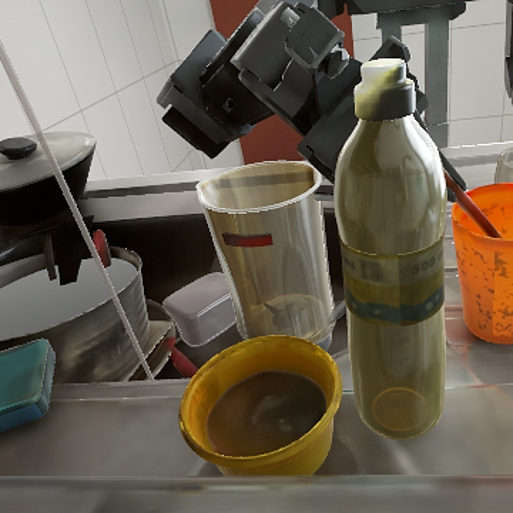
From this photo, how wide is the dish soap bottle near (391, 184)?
5.5 centimeters
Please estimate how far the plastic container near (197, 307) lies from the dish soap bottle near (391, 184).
49.8 centimeters
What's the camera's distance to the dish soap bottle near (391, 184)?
21.9 centimeters
